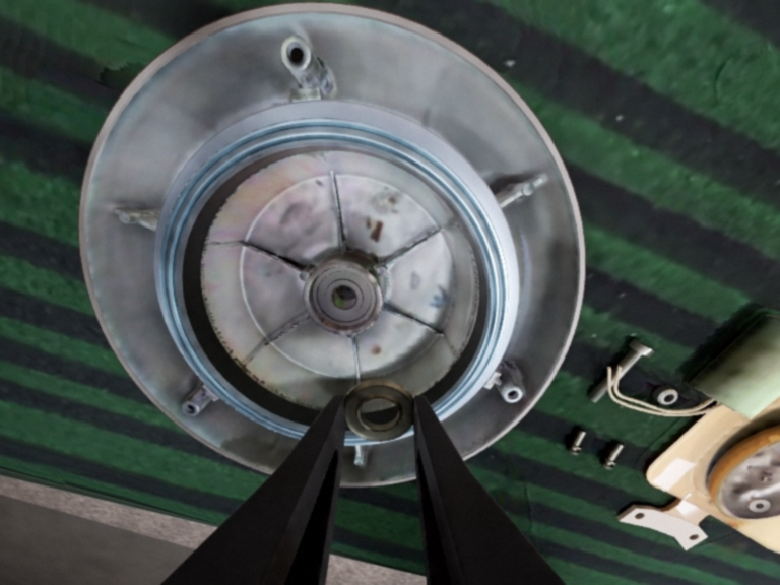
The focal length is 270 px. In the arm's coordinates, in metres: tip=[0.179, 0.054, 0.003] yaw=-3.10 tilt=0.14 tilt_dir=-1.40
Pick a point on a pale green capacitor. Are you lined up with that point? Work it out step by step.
Pale green capacitor: at (734, 381)
Where the gripper would land: (385, 324)
Gap right in the image ~ 0.190 m
Gap up in the image ~ -0.027 m
Image right, in the arm's axes = (cos(yaw), sin(yaw)) = (cos(-3.10), sin(-3.10)) = (-0.999, -0.042)
Image up, in the arm's axes = (-sin(yaw), cos(yaw)) = (0.042, -0.999)
Move = gap right * image right + gap up * image up = 0.190 * (-0.999, -0.042) + (-0.027) * (0.042, -0.999) = (-0.191, 0.019) m
Target = tip + move = (0.179, 0.054) + (-0.191, 0.019) = (-0.012, 0.073) m
Distance to move = sqrt((-0.191)**2 + 0.019**2) = 0.192 m
Lined up (within 0.02 m)? 0.192 >= 0.02, so no
